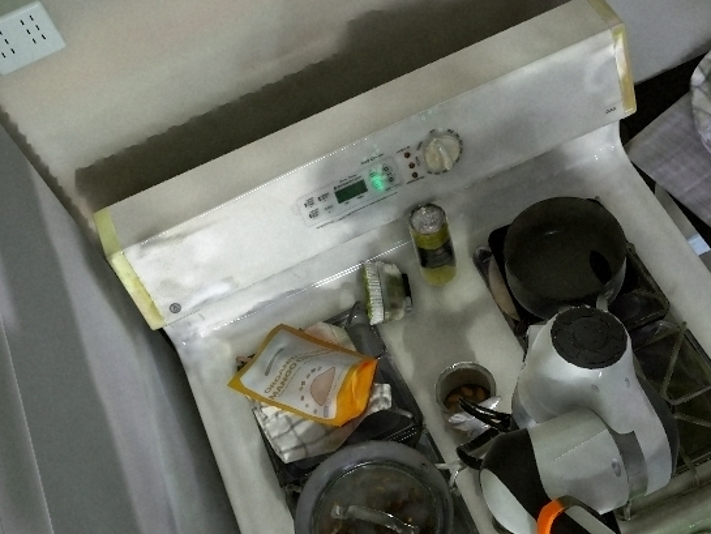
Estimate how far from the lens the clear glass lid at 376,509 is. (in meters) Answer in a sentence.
It's about 1.35 m away.
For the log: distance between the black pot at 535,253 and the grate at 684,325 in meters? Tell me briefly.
roughly 0.23 m
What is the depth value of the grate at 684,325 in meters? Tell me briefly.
Depth: 1.43 m.
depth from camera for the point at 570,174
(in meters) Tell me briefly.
1.62 m from the camera.
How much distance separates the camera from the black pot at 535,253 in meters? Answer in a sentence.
The black pot at 535,253 sits about 1.51 m away.
